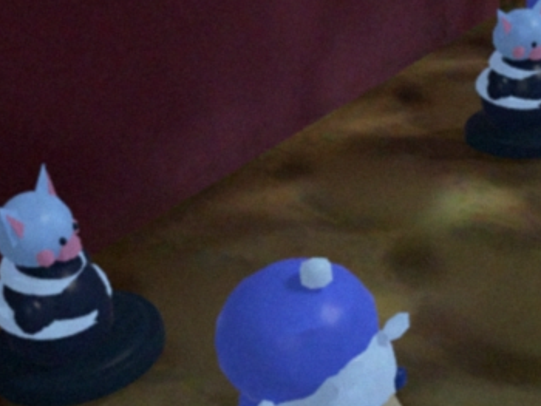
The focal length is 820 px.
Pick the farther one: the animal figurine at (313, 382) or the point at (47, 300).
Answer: The point at (47, 300)
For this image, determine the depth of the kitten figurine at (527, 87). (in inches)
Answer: 11.0 in
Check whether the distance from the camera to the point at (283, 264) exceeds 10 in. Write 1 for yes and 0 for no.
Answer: 0
